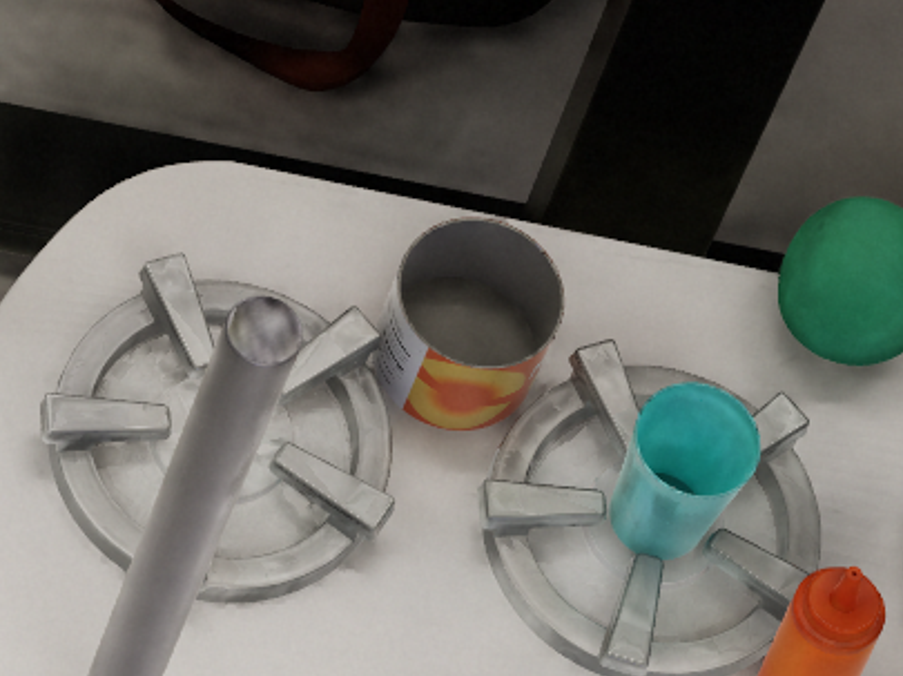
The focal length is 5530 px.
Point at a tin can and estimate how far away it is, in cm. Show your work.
Pixel: (493, 293)
Edges: (421, 421), (512, 225)
Apparent size = √((512 − 421)² + (421 − 225)²) = 216 px
Actual size ≈ 8.4 cm
Distance from the camera = focal length × actual size / apparent size = 5530 × 8.4 / 216 = 215.1 cm
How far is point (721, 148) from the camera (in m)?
2.498
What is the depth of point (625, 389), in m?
2.138
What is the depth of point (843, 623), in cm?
203.5
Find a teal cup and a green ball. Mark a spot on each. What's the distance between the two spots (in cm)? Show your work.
Teal cup: pixel (665, 462), depth ≈ 213.1 cm
Green ball: pixel (875, 255), depth ≈ 214.5 cm
Offset across the image ≈ 11.5 cm
Depth offset = 214.5 − 213.1 = 1.4 cm
Total distance = √(offset across the image² + depth offset²) = √(11.5² + 1.4²) = 11.6 cm
